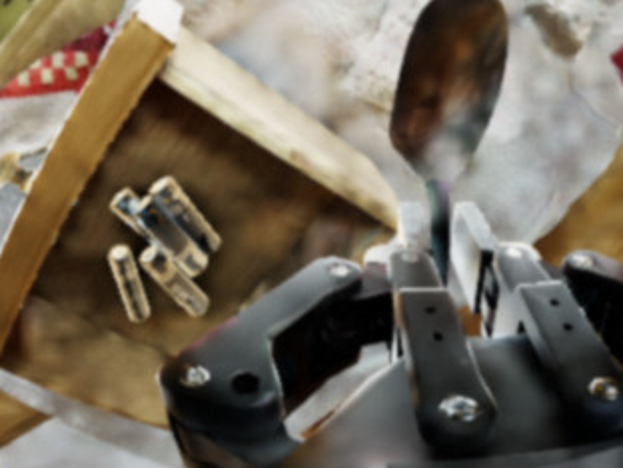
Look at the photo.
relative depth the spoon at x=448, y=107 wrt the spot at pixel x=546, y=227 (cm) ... -18.3
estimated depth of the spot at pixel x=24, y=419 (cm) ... 36.6
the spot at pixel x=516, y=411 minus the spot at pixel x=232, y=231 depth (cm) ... -20.1
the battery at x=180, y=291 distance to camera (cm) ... 27.9
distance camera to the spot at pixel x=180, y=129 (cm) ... 23.7
